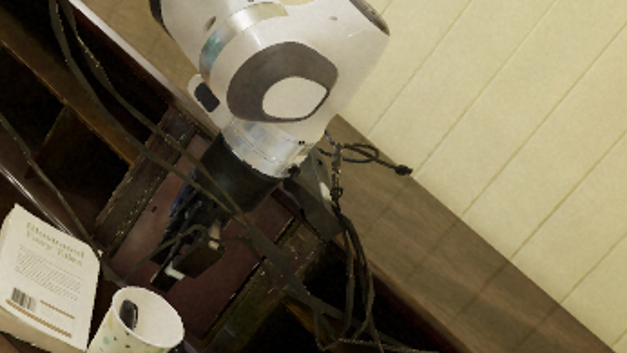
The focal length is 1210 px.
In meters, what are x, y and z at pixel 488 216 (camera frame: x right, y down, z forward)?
(0.226, 0.053, 1.610)

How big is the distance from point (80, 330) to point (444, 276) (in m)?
0.431

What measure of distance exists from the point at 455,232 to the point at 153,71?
0.437m

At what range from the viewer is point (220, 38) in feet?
3.388

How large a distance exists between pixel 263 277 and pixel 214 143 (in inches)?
12.22

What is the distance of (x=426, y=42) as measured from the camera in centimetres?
159.6

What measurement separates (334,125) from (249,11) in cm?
57.1

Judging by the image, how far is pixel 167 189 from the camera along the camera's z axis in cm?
145.2

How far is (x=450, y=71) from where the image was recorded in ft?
5.220

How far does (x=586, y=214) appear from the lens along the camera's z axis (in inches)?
61.37

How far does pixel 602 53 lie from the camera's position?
4.962ft

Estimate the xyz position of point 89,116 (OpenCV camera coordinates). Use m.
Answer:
(-0.280, -0.076, 1.499)

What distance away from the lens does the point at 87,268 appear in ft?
4.762

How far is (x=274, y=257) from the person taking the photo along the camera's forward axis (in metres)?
1.133

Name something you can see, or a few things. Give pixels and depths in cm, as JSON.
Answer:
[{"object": "white paperback book", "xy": [31, 295], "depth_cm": 134.1}]
